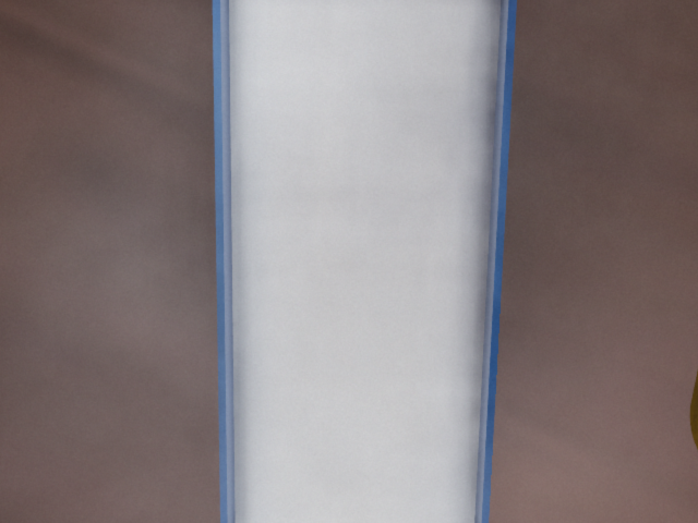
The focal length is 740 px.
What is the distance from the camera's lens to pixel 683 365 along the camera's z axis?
0.274m

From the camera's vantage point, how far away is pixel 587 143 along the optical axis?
0.856 feet

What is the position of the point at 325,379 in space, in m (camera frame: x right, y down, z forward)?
(-0.004, 0.018, 0.112)

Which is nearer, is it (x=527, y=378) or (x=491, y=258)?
(x=491, y=258)

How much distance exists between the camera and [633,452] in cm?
28.0

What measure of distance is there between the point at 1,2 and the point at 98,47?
0.117ft

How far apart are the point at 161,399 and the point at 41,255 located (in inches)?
2.69

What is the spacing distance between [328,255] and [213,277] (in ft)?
0.560

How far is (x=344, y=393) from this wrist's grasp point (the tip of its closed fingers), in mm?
15

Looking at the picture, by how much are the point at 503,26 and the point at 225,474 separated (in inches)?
2.92

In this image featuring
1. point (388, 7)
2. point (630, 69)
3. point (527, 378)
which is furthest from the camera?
point (527, 378)

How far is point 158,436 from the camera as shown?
28.4 centimetres

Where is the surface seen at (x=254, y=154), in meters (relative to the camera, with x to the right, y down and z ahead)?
(-0.013, -0.015, 0.107)

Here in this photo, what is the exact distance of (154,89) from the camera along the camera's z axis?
26.2 cm

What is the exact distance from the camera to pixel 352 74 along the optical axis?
0.104 metres

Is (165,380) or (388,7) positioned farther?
(165,380)

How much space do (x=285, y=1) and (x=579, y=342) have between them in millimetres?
205

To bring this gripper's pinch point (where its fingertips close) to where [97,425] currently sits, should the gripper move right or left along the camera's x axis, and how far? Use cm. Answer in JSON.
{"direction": "left", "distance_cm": 9.3}

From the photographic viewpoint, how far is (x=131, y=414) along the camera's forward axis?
28.3 centimetres

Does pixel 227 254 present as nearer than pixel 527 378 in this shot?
Yes

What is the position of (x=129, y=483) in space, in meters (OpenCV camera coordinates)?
(-0.084, 0.085, 0.288)

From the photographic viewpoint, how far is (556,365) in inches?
10.83

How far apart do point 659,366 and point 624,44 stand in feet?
0.386

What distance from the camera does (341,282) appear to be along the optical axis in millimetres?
109

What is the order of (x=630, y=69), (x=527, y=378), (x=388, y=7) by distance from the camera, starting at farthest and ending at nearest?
(x=527, y=378) → (x=630, y=69) → (x=388, y=7)

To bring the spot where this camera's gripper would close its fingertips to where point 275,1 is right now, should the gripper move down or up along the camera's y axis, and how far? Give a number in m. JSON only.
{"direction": "up", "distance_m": 0.051}

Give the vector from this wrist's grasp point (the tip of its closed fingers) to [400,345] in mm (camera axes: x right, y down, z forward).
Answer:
(9, -3, 13)
